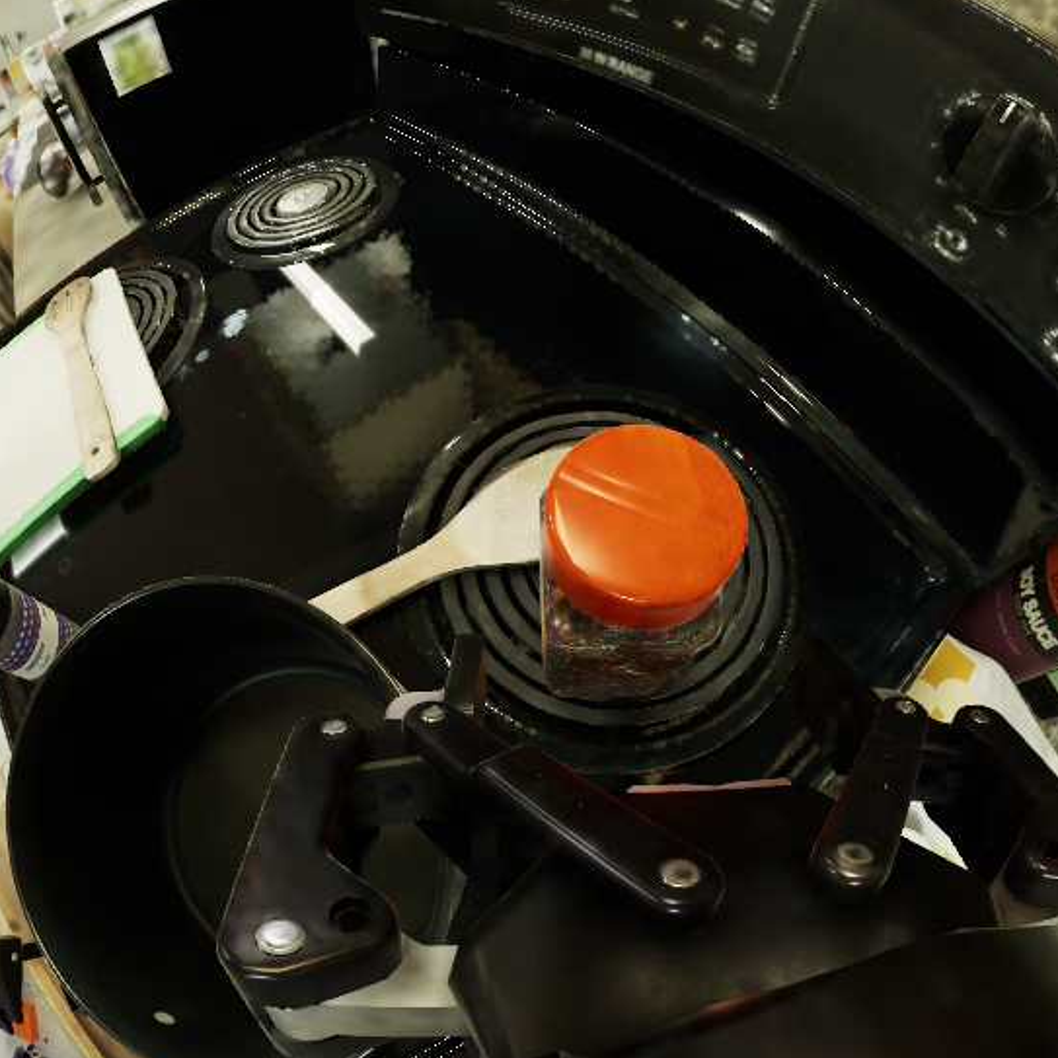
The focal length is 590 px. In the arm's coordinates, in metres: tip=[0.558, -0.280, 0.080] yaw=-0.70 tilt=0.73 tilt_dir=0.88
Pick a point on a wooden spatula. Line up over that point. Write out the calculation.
Wooden spatula: pixel (92, 425)
Where the gripper would land: (593, 712)
Offset right in the image ≈ -0.345 m
Offset up in the image ≈ 0.170 m
Image right, in the arm's axes = (cos(yaw), sin(yaw)) = (cos(-0.70), sin(-0.70)) = (0.765, -0.644)
Image up, in the arm's axes = (-sin(yaw), cos(yaw)) = (0.644, 0.765)
Move = offset right × image right + offset up × image up = -0.345 × (0.765, -0.644) + 0.170 × (0.644, 0.765) = (-0.154, 0.352) m
Target = tip + move = (0.558, -0.280) + (-0.154, 0.352) = (0.404, 0.072) m
Distance to move = √((-0.154)² + 0.352²) = 0.384 m
Lined up before moving (within 0.02 m)? 0.384 ≥ 0.02, so no
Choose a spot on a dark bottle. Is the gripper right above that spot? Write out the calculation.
Dark bottle: pixel (1016, 620)
Where the gripper would land: (593, 712)
Offset right in the image ≈ 0.265 m
Offset up in the image ≈ 0.040 m
Image right, in the arm's axes = (cos(yaw), sin(yaw)) = (cos(-0.70), sin(-0.70)) = (0.765, -0.644)
Image up, in the arm's axes = (-sin(yaw), cos(yaw)) = (0.644, 0.765)
Move = offset right × image right + offset up × image up = 0.265 × (0.765, -0.644) + 0.040 × (0.644, 0.765) = (0.228, -0.140) m
Target = tip + move = (0.558, -0.280) + (0.228, -0.140) = (0.786, -0.420) m
Distance to move = √(0.228² + (-0.140)²) = 0.268 m
Lined up (within 0.02 m)? 0.268 ≥ 0.02, so no
